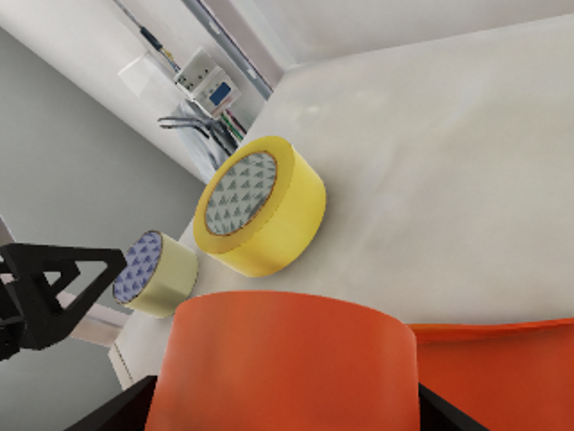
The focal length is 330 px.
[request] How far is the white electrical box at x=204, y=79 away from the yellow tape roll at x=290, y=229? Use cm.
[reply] A straight line from the white electrical box at x=204, y=79 to the yellow tape roll at x=290, y=229 would be 41.2 cm long.
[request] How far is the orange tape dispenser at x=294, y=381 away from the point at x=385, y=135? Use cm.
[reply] A straight line from the orange tape dispenser at x=294, y=381 to the point at x=385, y=135 would be 24.4 cm long.
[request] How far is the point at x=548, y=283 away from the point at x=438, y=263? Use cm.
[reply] A straight line from the point at x=548, y=283 to the point at x=438, y=263 would be 5.0 cm long.
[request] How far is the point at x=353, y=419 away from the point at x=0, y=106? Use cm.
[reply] A straight line from the point at x=353, y=419 to the point at x=0, y=106 would be 174.3 cm long.
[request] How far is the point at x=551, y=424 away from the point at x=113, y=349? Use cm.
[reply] A straight line from the point at x=551, y=424 to the point at x=113, y=349 would be 39.9 cm long.
